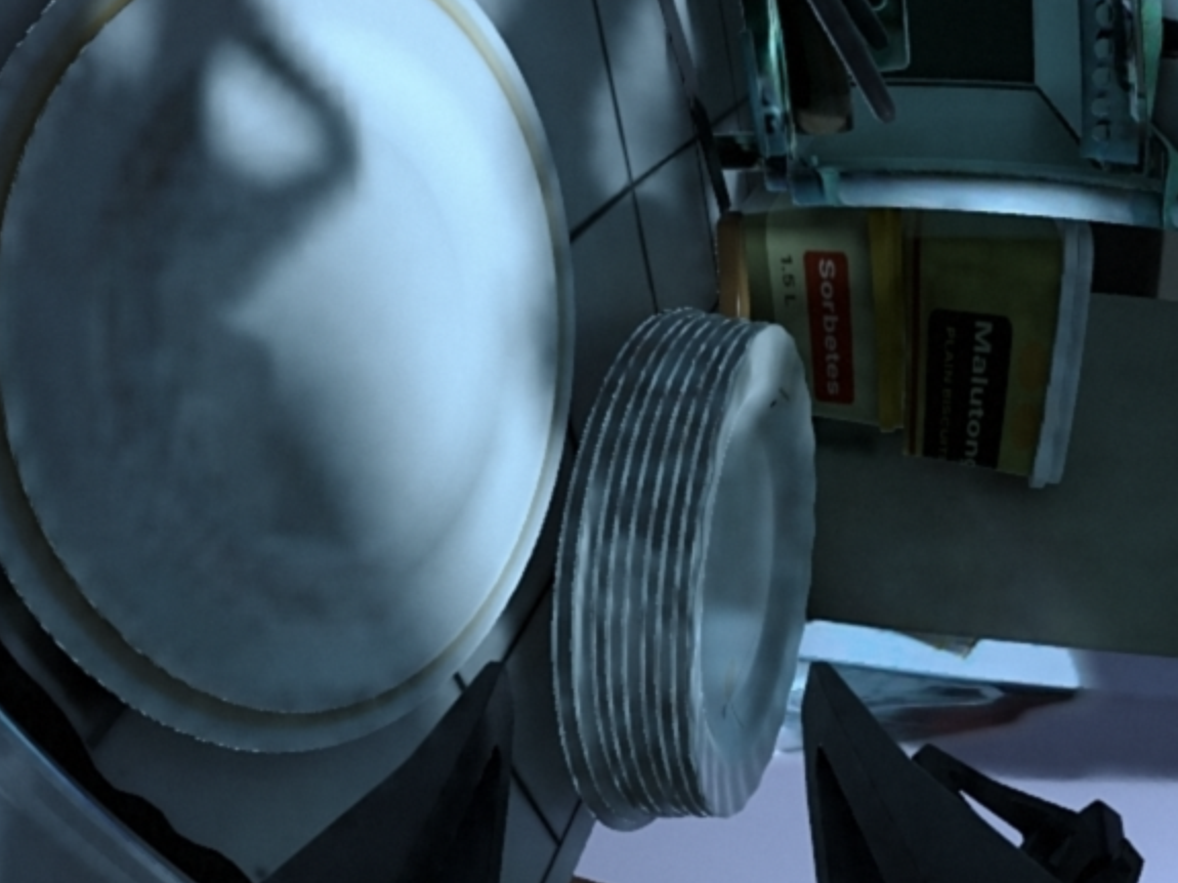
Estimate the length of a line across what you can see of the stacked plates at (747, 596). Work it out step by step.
Real size: about 22.8 cm
Endpoints: (724, 819), (776, 323)
Size in the image = sqrt((776 - 724)^2 + (819 - 323)^2) = 499 px
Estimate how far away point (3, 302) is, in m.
0.080
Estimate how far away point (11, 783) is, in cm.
9.5
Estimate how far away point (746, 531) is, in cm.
37.1
